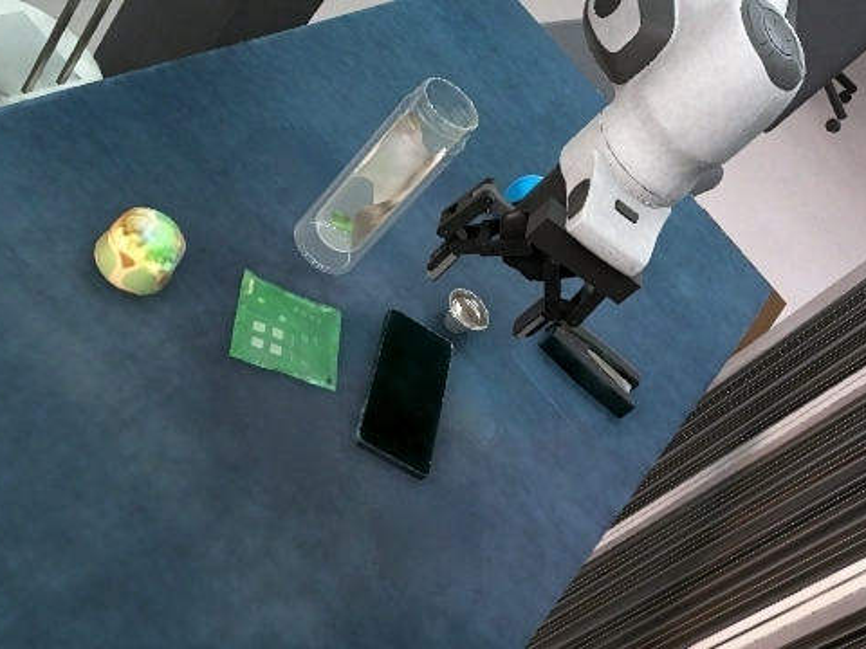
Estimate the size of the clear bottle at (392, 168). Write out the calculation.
Actual span ≈ 20.4 cm
Edges: (308, 262), (461, 92)
Span in pixels = sqrt((461 - 308)^2 + (262 - 92)^2) = 229 px
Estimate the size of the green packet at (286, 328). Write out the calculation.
Actual span ≈ 9.4 cm
Edges: (236, 312), (338, 346)
Span in pixels = sqrt((338 - 236)^2 + (346 - 312)^2) = 108 px
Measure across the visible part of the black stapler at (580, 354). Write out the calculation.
Actual span ≈ 11.5 cm
Edges: (548, 326), (633, 399)
Span in pixels = sqrt((633 - 548)^2 + (399 - 326)^2) = 112 px
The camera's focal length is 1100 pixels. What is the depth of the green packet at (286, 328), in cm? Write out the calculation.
Distance from the camera = focal length * actual span / span in pixels = 1100 * 9.4 / 108 = 95.7 cm
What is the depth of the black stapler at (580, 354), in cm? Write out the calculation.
Distance from the camera = focal length * actual span / span in pixels = 1100 * 11.5 / 112 = 112.9 cm
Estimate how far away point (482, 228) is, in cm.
88.9
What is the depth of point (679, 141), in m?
0.75
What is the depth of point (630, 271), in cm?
78.2
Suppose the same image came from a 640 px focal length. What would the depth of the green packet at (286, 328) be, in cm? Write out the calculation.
Distance from the camera = focal length * actual span / span in pixels = 640 * 9.4 / 108 = 55.7 cm
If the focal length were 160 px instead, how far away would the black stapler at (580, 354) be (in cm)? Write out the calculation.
Distance from the camera = focal length * actual span / span in pixels = 160 * 11.5 / 112 = 16.4 cm
